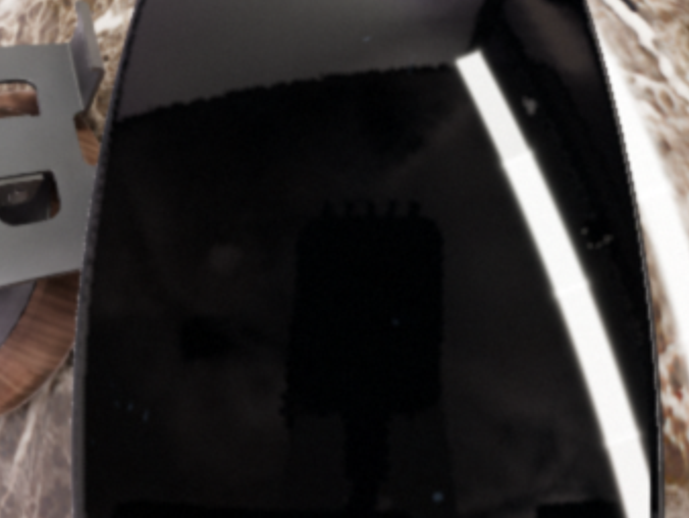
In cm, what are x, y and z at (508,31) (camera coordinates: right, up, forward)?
(2.3, 3.4, 7.5)

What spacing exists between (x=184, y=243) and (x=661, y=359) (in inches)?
3.86

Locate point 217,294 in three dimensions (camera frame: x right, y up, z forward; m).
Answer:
(-0.015, -0.004, 0.063)

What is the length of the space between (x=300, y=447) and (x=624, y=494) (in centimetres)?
3.7

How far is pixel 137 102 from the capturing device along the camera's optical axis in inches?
2.88

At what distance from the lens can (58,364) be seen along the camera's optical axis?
0.12 meters

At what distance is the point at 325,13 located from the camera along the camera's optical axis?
0.08 m

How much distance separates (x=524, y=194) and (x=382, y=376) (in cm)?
2.8

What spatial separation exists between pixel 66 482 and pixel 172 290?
0.290 ft

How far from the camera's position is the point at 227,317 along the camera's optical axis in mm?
62

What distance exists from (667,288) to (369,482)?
3.47 inches

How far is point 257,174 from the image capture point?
2.68 inches

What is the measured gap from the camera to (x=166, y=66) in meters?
0.07

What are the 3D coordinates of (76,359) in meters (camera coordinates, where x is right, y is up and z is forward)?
(-0.033, -0.011, 0.062)

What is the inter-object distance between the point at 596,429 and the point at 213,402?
4.3cm

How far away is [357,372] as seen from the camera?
59mm

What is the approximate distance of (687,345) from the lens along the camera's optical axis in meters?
0.10

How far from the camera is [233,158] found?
69 millimetres
